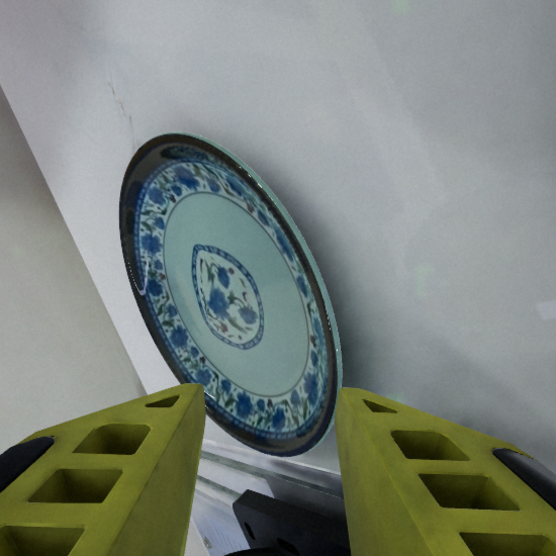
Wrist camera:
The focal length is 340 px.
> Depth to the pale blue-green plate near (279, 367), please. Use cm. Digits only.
15.8
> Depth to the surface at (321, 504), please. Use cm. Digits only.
18.2
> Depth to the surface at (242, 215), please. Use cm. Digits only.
13.9
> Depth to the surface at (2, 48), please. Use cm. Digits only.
29.0
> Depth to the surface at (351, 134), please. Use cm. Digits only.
10.3
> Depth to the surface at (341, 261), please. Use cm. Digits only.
12.2
